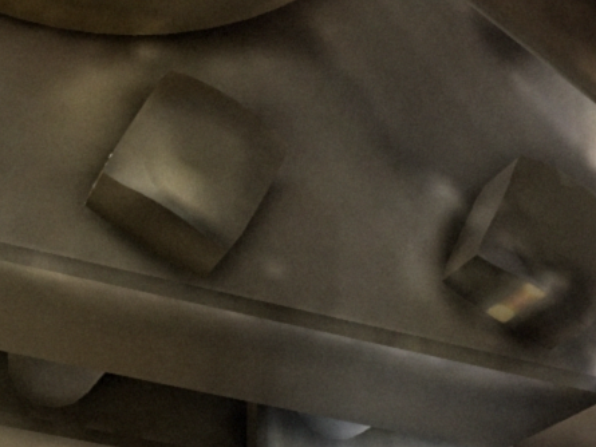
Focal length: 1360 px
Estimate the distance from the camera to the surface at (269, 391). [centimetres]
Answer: 8.5cm
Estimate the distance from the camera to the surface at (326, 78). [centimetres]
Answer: 8.2cm
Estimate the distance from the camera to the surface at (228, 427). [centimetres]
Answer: 10.5cm
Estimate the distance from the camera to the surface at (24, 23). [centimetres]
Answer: 7.6cm
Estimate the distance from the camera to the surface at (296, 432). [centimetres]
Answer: 10.2cm
